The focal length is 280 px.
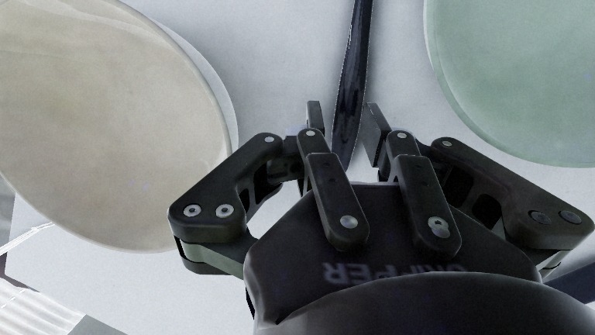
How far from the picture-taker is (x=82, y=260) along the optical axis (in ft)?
0.990

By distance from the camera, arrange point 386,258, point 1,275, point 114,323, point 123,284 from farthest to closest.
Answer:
point 1,275
point 114,323
point 123,284
point 386,258

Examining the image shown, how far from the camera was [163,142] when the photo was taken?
224 millimetres

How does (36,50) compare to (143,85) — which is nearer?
(36,50)

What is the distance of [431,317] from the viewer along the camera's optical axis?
0.125 feet

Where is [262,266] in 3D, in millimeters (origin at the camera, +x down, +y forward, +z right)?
(26, 73, -9)

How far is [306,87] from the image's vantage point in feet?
0.643

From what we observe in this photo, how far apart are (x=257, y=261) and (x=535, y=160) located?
0.430 ft

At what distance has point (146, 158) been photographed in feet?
0.741

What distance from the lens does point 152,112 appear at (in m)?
0.214

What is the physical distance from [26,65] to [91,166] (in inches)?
2.92

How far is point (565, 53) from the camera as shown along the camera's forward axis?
0.162 meters

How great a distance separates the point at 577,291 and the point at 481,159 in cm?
19.9

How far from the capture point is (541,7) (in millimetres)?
158

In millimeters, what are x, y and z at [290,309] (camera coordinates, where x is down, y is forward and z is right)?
(32, 63, -2)

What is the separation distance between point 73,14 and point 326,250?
0.583ft

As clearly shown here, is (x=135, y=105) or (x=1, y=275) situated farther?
(x=1, y=275)

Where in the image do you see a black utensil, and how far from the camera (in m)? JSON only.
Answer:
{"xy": [346, 120], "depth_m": 0.187}
